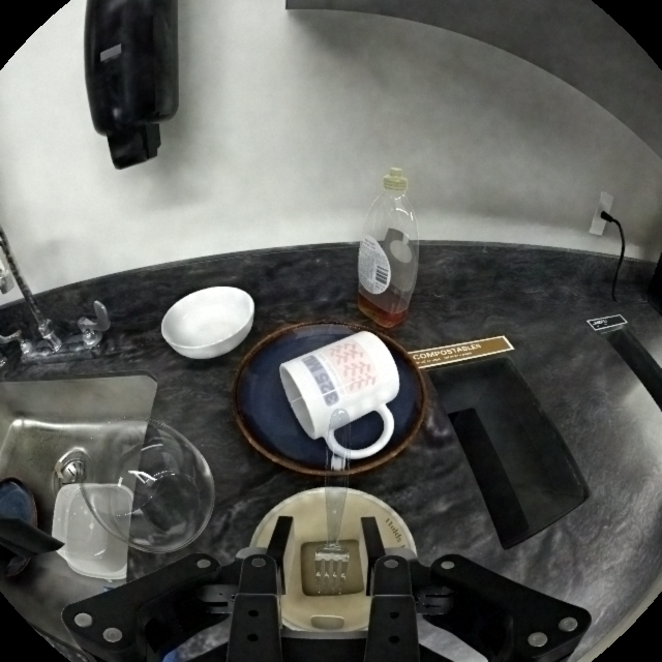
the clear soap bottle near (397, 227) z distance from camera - 33 cm
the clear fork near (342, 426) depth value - 14 cm
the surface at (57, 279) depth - 36 cm
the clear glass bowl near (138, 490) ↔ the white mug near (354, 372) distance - 26 cm
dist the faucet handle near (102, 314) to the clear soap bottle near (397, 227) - 41 cm
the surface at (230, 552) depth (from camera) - 20 cm
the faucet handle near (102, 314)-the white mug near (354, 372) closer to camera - the white mug
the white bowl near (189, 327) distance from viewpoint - 41 cm
